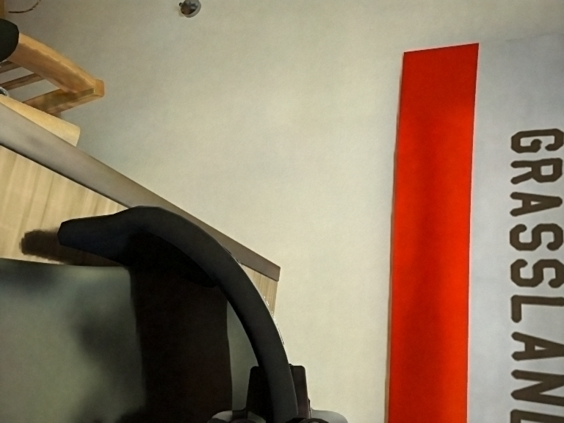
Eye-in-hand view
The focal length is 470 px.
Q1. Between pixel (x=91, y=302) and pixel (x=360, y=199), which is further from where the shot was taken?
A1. My answer is pixel (x=360, y=199).

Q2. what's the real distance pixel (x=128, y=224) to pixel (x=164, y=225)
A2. 1.2 centimetres or so.

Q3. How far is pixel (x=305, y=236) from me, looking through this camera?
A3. It's roughly 88.2 centimetres from the lens.

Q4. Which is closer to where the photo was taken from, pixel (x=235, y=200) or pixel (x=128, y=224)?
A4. Pixel (x=128, y=224), by the look of it.

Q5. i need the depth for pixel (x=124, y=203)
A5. That's 22.0 centimetres.

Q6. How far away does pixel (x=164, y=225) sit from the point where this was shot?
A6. 14.9 centimetres from the camera.

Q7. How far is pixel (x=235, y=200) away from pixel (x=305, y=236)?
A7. It's about 17.6 centimetres.

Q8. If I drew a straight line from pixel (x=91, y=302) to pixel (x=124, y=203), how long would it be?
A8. About 7.3 centimetres, straight-line.

